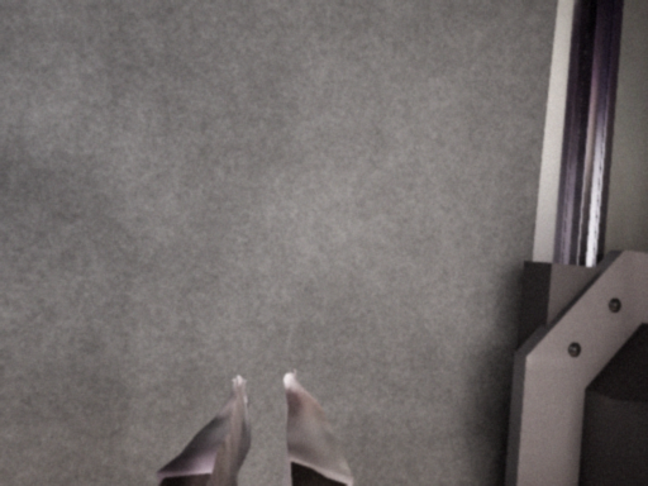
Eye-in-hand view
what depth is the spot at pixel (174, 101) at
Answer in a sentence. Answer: The z-distance from the camera to the spot at pixel (174, 101) is 9.5 inches.
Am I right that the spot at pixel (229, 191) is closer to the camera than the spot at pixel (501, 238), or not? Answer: yes
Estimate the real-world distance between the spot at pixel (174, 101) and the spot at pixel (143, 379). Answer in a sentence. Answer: Taking depth into account, the spot at pixel (174, 101) and the spot at pixel (143, 379) are 5.3 inches apart.
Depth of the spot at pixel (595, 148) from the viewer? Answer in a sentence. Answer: Seen from the camera, the spot at pixel (595, 148) lies at a depth of 11.9 inches.
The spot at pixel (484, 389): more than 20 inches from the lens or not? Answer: no
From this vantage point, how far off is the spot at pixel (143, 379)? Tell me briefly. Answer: The depth of the spot at pixel (143, 379) is 9.4 inches.
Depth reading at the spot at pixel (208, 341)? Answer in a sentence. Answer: From the lens, the spot at pixel (208, 341) is about 9.8 inches away.
